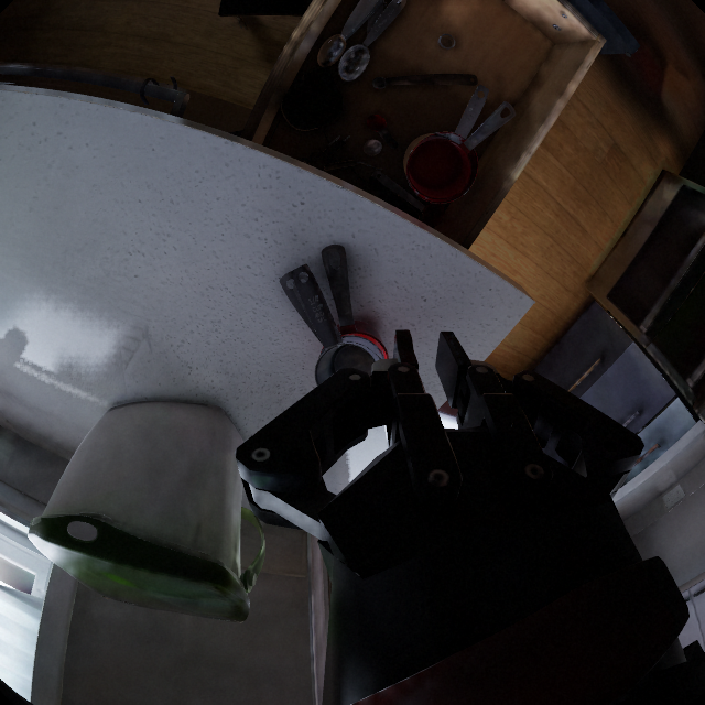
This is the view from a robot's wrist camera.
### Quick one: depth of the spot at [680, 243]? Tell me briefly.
The depth is 82.6 cm.

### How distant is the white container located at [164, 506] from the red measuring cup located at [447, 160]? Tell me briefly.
Roughly 48.1 cm.

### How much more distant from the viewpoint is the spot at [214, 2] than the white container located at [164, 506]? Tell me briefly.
The gap is 32.7 cm.

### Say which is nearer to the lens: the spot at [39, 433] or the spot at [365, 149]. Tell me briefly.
It looks like the spot at [365, 149] is nearer.

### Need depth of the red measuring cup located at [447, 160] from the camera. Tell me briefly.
I'd estimate 35.1 cm.

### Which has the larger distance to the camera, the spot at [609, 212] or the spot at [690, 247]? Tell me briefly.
The spot at [609, 212], by depth.

